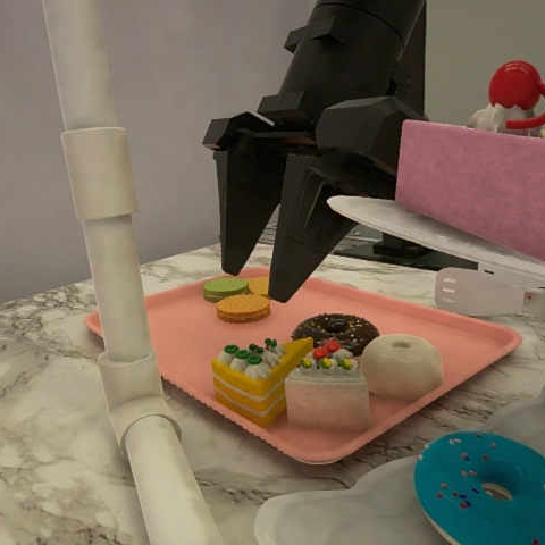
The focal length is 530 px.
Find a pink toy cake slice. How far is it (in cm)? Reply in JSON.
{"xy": [476, 186], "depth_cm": 14.6}
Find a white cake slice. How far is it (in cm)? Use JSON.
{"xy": [325, 395], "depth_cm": 29.5}
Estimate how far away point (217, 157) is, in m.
0.34
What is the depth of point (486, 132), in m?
0.14
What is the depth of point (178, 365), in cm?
39.6
